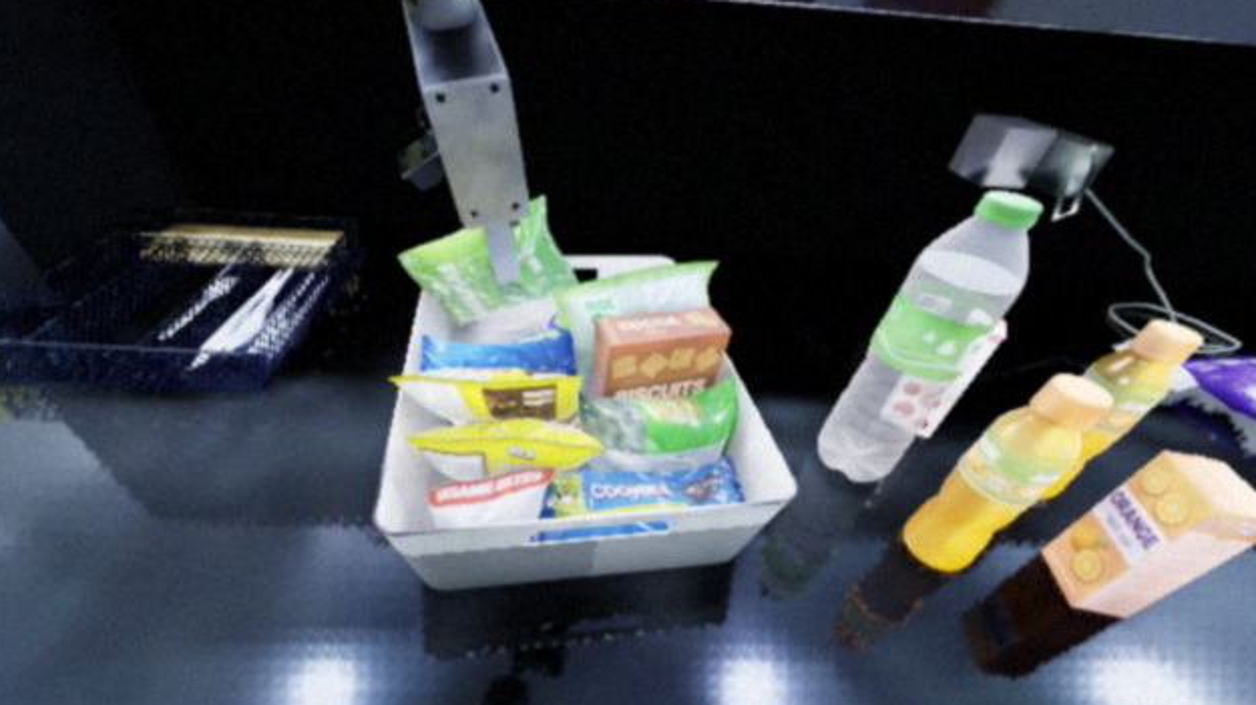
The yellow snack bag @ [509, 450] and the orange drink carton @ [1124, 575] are 41.7 centimeters apart.
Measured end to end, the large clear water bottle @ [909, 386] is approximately 21.2 centimeters.
